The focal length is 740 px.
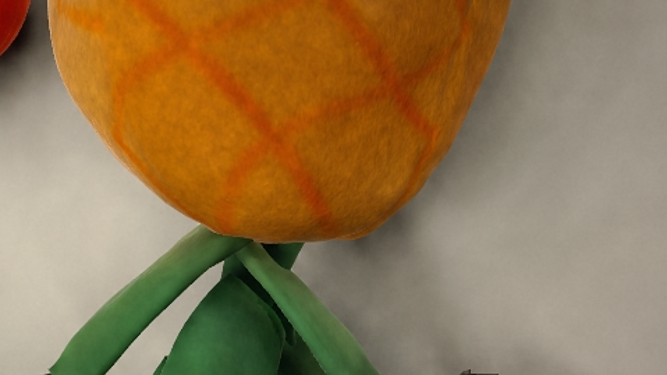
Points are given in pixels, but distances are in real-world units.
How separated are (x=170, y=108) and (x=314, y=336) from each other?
0.047 m

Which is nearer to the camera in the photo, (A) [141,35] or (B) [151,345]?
(A) [141,35]

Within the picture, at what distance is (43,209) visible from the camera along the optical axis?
194 mm

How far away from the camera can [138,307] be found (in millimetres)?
114

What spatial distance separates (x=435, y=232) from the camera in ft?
0.524

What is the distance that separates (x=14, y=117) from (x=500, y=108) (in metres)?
0.131

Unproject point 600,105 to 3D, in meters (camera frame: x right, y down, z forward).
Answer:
(0.055, -0.017, 0.153)

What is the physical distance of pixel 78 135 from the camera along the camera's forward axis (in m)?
0.194

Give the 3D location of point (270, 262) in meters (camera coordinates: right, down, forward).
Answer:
(-0.011, 0.013, 0.128)

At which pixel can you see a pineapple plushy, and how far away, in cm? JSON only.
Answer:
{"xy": [326, 103], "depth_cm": 10.8}

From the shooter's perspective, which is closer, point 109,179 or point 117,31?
point 117,31

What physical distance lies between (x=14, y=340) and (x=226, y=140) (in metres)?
0.118

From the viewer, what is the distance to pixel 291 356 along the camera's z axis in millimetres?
145

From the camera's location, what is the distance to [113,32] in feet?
0.345

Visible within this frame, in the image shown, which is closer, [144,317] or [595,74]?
[144,317]

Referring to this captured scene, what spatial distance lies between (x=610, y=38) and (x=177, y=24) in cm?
9.6

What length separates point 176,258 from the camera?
12.1 cm

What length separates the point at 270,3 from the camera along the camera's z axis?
0.332ft
